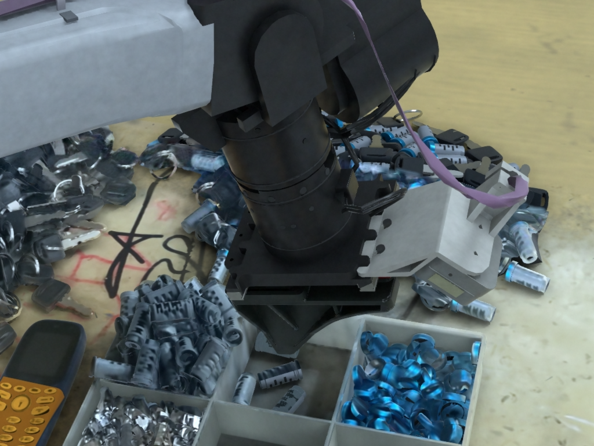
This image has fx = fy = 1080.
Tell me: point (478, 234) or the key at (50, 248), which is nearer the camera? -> point (478, 234)
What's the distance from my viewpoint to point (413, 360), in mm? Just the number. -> 741
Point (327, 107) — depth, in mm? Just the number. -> 592
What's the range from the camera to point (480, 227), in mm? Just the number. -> 595
